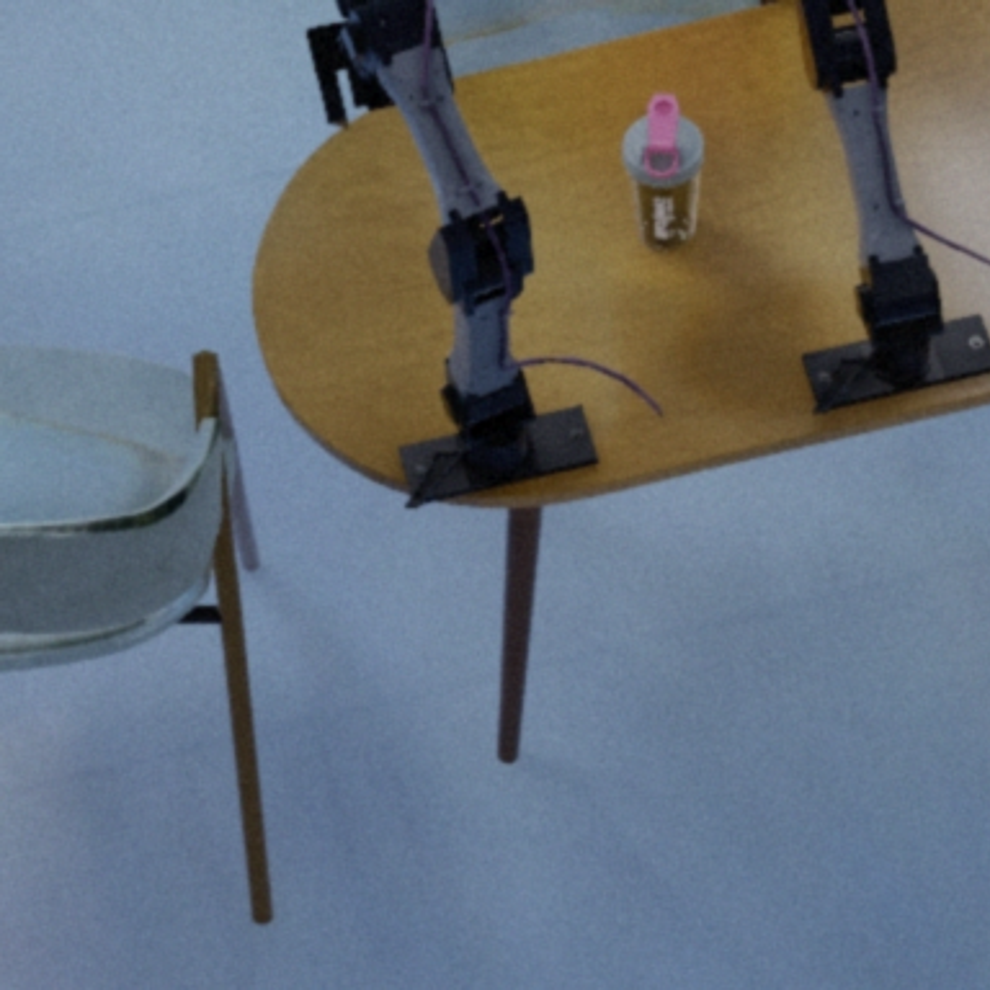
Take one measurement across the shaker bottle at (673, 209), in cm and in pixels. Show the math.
Real size ≈ 6.9 cm
Edges: (634, 211), (696, 209)
Apparent size = √((696 - 634)² + (211 - 209)²) = 62 px
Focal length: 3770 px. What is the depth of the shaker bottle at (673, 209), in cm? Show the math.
Distance = focal length × real size / apparent size = 3770 × 6.9 / 62 = 419.6 cm
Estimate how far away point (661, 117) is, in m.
4.14
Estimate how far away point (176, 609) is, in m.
4.27
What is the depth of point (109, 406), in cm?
440.5
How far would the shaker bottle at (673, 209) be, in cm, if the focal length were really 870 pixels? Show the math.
Distance = focal length × real size / apparent size = 870 × 6.9 / 62 = 96.8 cm
